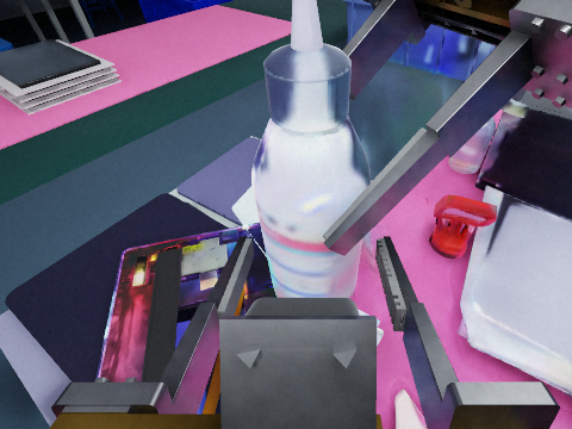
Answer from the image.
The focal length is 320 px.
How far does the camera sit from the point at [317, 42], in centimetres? Approximately 9.5 centimetres.
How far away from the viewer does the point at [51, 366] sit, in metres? Approximately 0.273 metres.
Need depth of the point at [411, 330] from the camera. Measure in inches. 4.5 inches.
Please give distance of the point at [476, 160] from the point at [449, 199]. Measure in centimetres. Roughly 16.0 centimetres in a straight line.
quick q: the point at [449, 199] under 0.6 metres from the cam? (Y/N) Y.
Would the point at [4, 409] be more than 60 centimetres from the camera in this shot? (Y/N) N.
